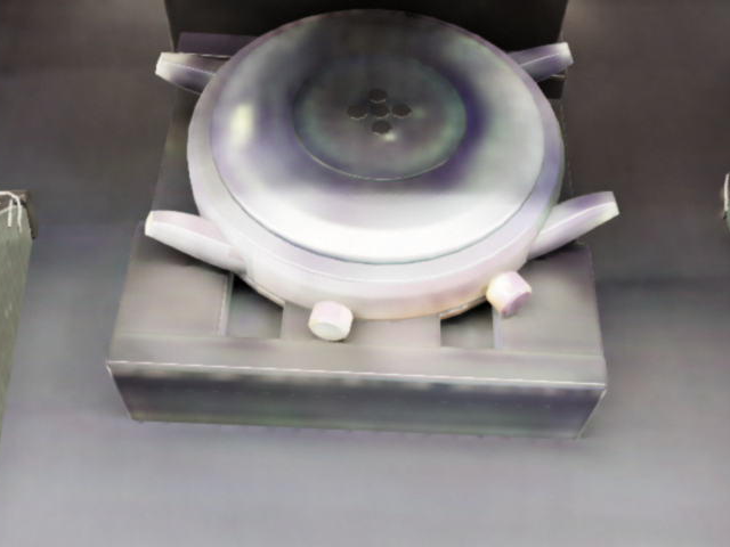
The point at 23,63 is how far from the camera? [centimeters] It's 15.4cm away.
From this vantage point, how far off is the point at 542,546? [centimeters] Somewhere near 11.0cm.
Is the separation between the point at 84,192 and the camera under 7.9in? Yep.
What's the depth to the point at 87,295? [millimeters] Estimated at 128mm.
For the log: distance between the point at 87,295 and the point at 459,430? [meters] Straight line: 0.057m.
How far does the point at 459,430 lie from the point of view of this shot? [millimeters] About 117mm.
